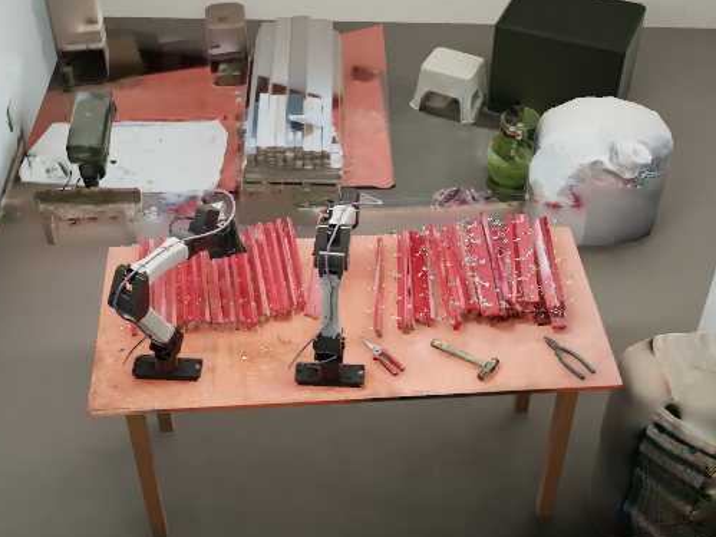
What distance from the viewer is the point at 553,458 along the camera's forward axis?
359.1cm

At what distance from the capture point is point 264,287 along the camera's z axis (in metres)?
3.421

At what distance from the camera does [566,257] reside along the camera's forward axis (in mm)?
3454

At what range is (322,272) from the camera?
297.7 cm

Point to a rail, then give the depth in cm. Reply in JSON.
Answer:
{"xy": [227, 315], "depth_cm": 332.0}

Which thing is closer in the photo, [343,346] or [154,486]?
[343,346]

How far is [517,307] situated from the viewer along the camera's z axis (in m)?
3.310

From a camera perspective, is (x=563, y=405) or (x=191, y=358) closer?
(x=191, y=358)

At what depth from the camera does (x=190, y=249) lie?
117.96 inches

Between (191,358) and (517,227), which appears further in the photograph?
(517,227)

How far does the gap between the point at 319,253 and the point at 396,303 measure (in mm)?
490

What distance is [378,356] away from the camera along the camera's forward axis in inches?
127.04

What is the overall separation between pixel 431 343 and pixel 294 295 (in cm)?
44.6

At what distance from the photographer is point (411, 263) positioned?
350.4cm

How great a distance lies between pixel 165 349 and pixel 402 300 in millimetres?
728

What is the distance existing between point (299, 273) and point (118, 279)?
0.726 m

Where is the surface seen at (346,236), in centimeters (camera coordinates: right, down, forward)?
(-3.1, -8.6, 296.2)

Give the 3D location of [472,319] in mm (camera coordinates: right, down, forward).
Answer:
(345, 153, 3341)
